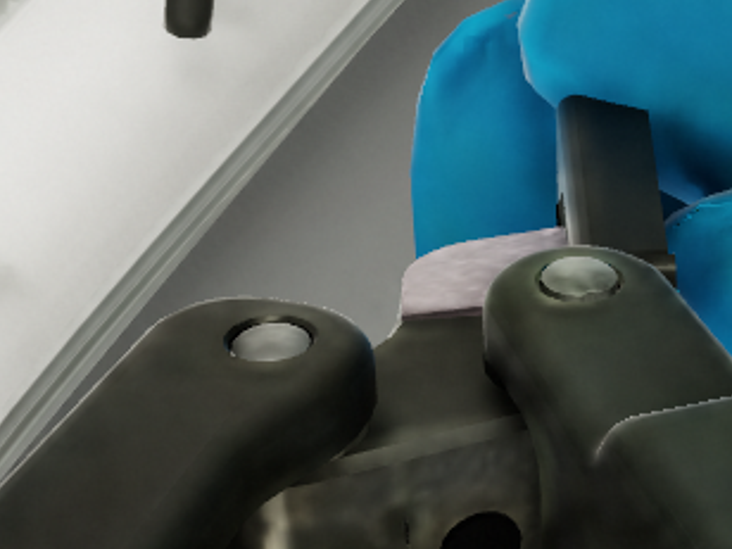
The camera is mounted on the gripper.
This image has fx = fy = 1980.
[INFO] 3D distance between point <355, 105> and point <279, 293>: 1.2 in
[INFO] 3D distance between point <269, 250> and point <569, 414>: 6.7 in
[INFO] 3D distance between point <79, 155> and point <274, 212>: 1.1 in
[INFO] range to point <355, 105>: 10.4 in
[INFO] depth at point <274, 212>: 10.7 in
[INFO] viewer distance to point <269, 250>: 10.9 in
